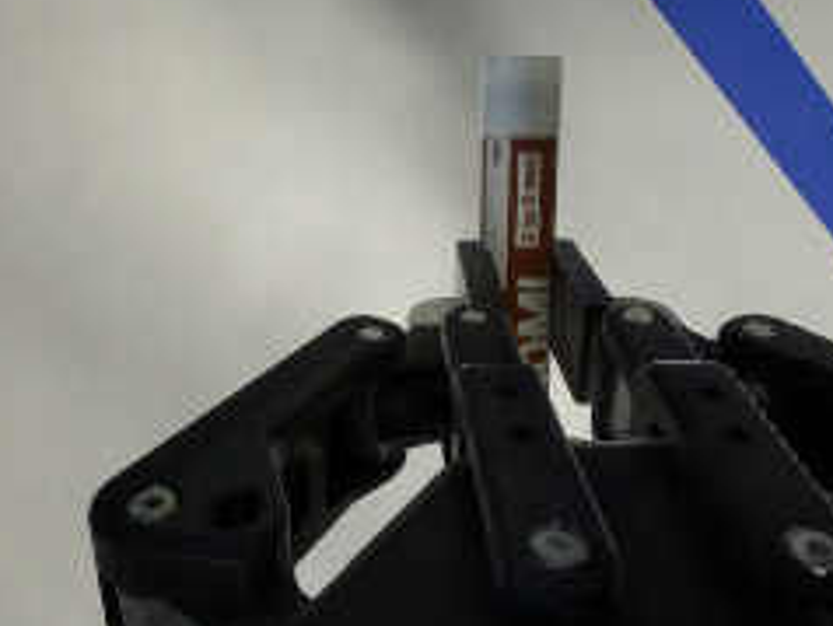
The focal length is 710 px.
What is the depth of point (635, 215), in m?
0.241
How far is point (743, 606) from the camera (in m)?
0.072
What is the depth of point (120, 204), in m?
0.239
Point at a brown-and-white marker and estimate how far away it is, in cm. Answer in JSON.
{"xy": [530, 187], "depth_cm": 15.4}
